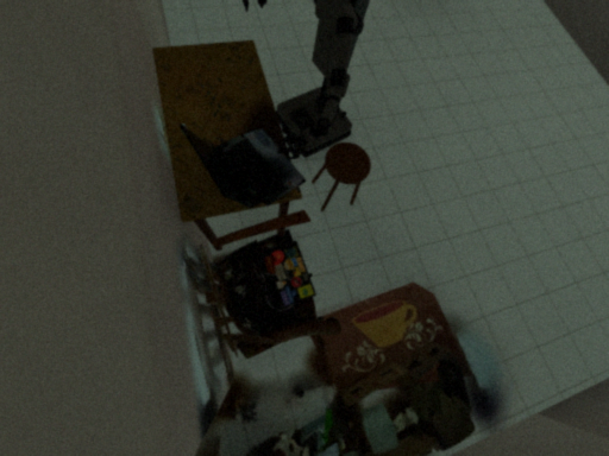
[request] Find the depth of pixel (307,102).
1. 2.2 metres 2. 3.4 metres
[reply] 1
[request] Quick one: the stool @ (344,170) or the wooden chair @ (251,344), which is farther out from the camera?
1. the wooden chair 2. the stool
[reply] 2
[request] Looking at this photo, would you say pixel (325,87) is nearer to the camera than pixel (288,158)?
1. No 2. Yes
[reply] 1
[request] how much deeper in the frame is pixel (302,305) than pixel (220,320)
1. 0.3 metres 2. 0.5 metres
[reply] 1
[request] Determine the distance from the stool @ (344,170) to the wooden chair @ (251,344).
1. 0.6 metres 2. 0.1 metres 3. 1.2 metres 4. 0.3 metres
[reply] 3
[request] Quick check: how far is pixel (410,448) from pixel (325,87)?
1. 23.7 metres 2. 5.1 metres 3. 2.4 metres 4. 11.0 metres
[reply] 3
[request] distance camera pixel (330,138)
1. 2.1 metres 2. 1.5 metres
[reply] 1
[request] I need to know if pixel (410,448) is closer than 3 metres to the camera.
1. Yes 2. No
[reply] 1
